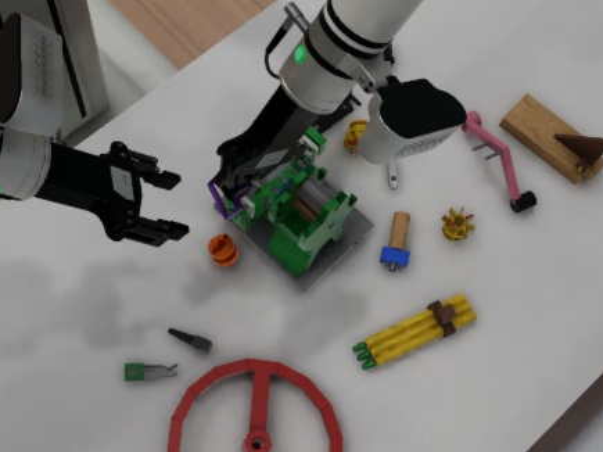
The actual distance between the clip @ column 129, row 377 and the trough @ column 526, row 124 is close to 0.537 meters.
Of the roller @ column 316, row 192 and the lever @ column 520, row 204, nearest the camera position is the roller.
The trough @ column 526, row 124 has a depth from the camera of 1.051 meters.
